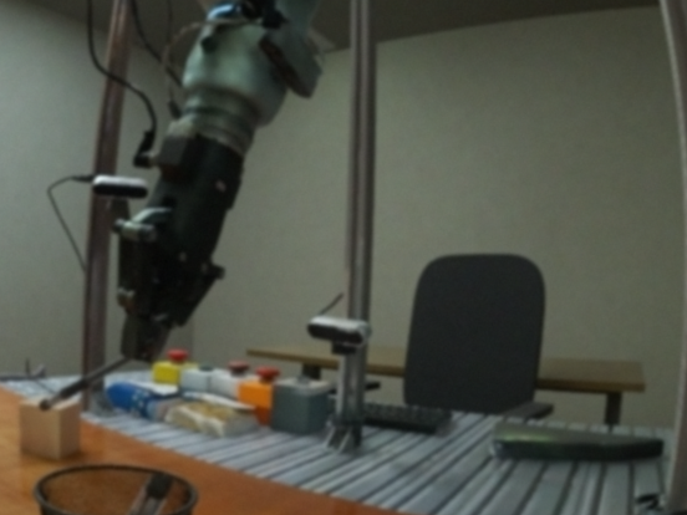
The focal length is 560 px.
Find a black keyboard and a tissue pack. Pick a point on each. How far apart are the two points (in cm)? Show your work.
Black keyboard: pixel (433, 424), depth ≈ 83.6 cm
Tissue pack: pixel (228, 421), depth ≈ 80.9 cm
Gap across the image ≈ 31.9 cm
Depth gap = 83.6 - 80.9 = 2.7 cm
Straight-line distance = √(gap across the image² + depth gap²) = √(31.9² + 2.7²) = 32.0 cm
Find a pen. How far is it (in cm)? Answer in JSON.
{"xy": [140, 511], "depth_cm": 24.3}
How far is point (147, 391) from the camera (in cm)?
89.6
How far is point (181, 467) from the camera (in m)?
0.631
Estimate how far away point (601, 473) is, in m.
0.633
